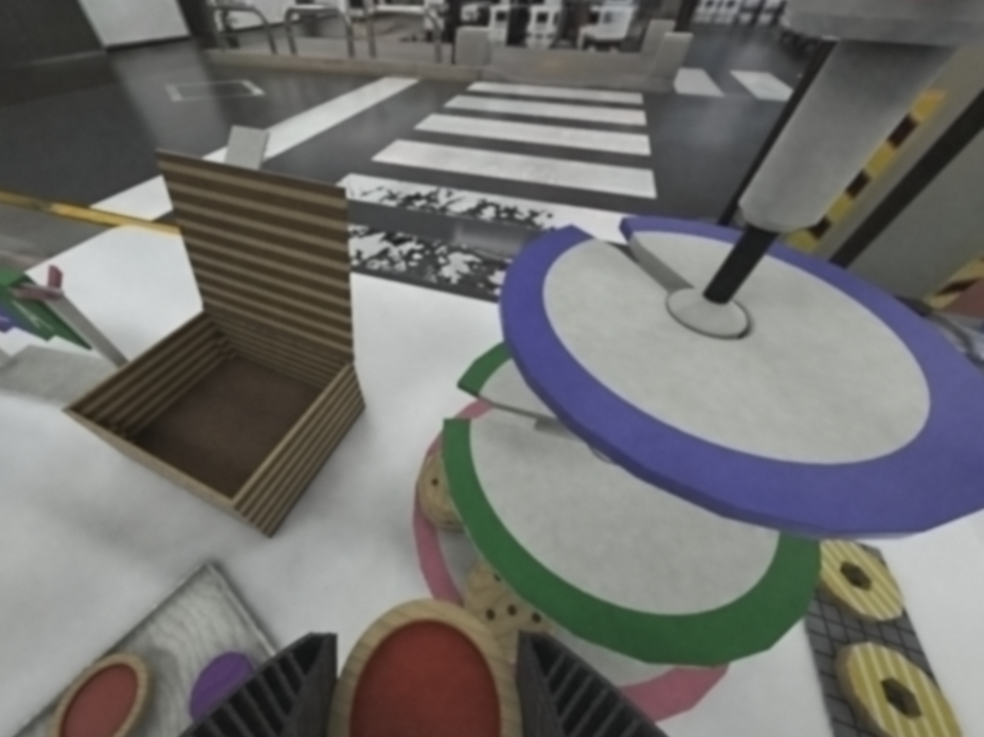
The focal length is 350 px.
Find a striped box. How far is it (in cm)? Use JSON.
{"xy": [261, 254], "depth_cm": 31.4}
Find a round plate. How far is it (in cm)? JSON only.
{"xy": [829, 347], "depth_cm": 10.8}
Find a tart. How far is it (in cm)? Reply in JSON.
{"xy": [408, 723], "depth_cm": 9.6}
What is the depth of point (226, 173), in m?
0.28
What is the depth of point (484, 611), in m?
0.18
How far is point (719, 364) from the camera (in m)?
0.10
